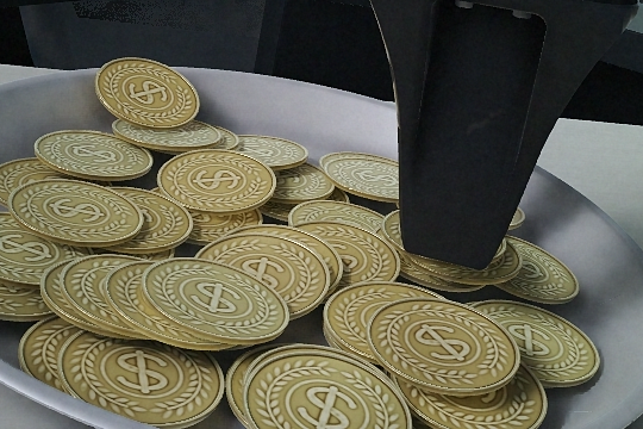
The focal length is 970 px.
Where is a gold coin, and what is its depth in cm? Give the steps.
Position in the image: (451, 359)
Opposite edges: (368, 321), (516, 371)
Size in the image = √((516 - 368)² + (371 - 321)²) = 156 px
True size ≈ 3.4 cm
Depth = focal length × true size / size in the image = 970 × 3.4 / 156 = 21.1 cm
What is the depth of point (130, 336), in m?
0.201
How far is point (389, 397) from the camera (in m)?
0.198
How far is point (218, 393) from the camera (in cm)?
19.7
